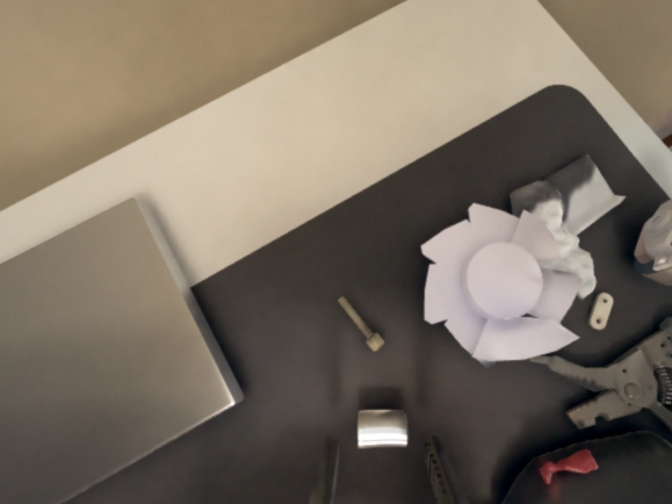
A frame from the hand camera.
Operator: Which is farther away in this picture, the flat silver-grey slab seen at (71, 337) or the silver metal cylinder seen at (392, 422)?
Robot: flat silver-grey slab
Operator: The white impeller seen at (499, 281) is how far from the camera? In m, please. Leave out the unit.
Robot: 0.144
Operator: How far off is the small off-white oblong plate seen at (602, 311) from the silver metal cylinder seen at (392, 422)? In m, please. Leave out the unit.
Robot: 0.155
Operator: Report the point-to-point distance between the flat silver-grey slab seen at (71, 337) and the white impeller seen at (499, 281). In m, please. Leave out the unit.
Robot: 0.257
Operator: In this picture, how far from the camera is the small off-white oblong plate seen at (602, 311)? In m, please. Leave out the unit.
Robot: 0.156
